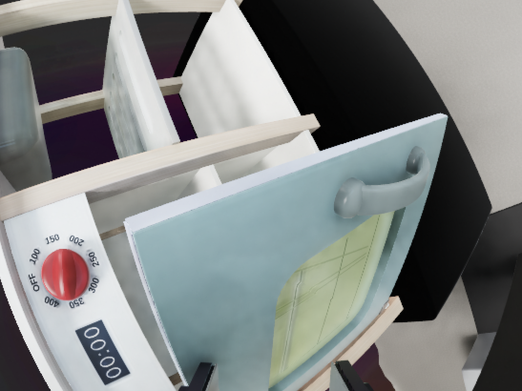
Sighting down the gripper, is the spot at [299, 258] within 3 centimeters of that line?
no
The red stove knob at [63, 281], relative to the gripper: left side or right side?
left
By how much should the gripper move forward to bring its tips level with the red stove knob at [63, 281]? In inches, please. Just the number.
1.9
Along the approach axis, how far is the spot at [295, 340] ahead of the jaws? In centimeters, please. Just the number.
8.5
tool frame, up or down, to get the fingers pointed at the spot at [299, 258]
up
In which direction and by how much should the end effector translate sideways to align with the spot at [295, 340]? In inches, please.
right 0.7
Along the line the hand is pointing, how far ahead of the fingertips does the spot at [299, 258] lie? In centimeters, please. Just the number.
0.7
